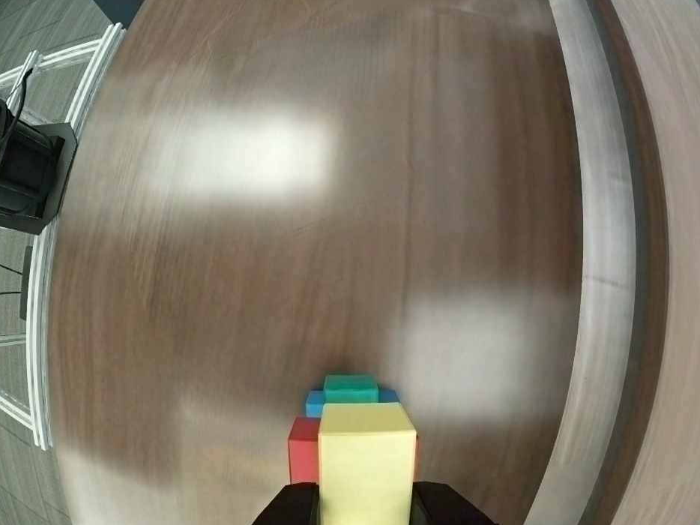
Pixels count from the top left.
- the spot at (526, 64) camera depth: 24.9 centimetres
- camera-to-spot at (680, 421) distance: 9.8 centimetres
- depth at the spot at (330, 208): 23.2 centimetres
- the spot at (208, 364) ↔ the spot at (680, 421) distance: 30.4 centimetres
- Distance (the spot at (41, 285), the spot at (526, 64)): 52.3 centimetres
- distance camera to the spot at (208, 364): 22.1 centimetres
